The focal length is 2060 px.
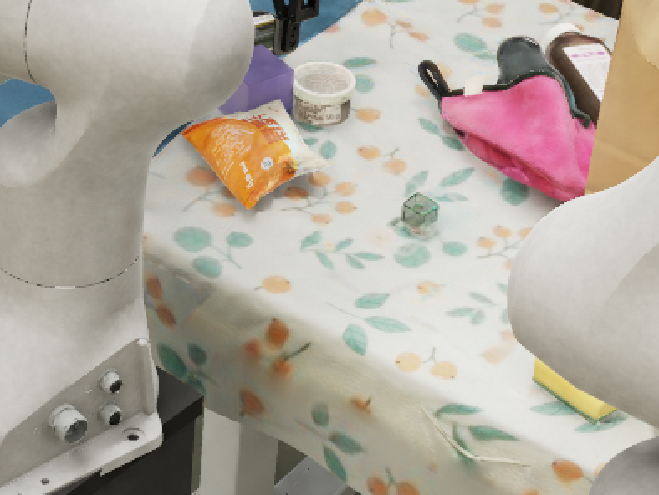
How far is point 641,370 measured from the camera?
3.593 feet

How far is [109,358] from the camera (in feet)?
4.802

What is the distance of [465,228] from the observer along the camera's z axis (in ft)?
5.828

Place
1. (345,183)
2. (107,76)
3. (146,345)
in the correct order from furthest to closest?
(345,183), (146,345), (107,76)

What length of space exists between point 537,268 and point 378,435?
55.1 cm

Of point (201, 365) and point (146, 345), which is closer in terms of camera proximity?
point (146, 345)

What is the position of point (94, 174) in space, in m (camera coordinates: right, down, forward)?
(-0.155, -0.048, 1.367)

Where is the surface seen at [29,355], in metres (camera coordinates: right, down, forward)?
(-0.208, 0.075, 1.437)

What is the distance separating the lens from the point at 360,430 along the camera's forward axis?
1664 millimetres

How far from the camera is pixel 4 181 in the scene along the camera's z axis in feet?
4.565

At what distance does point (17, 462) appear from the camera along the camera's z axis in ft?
4.762

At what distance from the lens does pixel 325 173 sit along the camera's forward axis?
1.823 m

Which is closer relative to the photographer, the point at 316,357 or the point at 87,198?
the point at 87,198

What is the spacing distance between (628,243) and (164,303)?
71.4 centimetres

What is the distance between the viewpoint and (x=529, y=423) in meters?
1.583

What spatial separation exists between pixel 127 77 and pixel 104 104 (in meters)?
0.029

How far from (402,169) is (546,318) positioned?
2.372ft

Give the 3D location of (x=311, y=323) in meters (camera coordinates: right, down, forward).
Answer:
(-0.014, 0.061, 1.657)

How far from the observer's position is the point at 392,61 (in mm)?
1974

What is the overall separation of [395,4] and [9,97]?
41.5cm

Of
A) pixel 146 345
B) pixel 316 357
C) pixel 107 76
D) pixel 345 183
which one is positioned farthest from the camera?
pixel 345 183

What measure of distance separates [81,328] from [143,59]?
0.790 feet

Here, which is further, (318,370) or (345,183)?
(345,183)
